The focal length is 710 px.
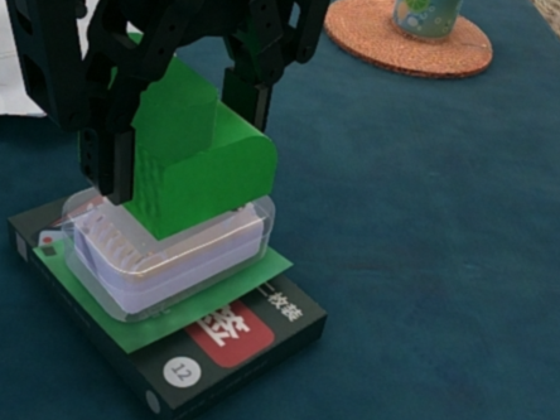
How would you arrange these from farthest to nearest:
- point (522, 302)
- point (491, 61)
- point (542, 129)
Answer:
point (491, 61), point (542, 129), point (522, 302)

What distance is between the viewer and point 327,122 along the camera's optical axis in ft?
1.708

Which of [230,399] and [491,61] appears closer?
[230,399]

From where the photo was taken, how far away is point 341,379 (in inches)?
13.51

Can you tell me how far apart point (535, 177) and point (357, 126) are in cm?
13.1

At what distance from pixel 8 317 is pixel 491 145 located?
1.179 ft

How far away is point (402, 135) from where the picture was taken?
20.62 inches

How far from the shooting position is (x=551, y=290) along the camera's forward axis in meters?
0.417

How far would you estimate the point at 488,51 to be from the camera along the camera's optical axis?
644 mm

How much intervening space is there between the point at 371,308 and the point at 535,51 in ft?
1.337

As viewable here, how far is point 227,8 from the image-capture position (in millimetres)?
269

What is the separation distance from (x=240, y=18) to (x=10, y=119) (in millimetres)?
246

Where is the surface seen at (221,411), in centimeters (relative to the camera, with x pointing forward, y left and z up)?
(31.9, 2.6, -9.0)

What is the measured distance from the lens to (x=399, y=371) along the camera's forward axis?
35.2 cm

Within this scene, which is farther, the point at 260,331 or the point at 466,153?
the point at 466,153

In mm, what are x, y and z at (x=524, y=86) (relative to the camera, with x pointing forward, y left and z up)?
(617, -211, 107)

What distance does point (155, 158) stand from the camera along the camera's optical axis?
0.882 ft
